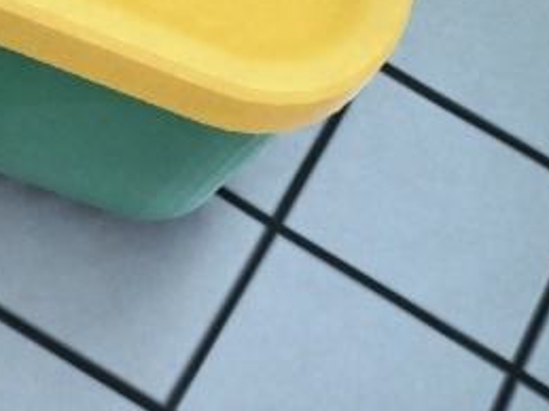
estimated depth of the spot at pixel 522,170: 20 centimeters
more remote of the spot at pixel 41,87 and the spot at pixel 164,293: The spot at pixel 164,293
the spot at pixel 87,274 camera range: 17 centimeters
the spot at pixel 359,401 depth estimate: 17 centimeters
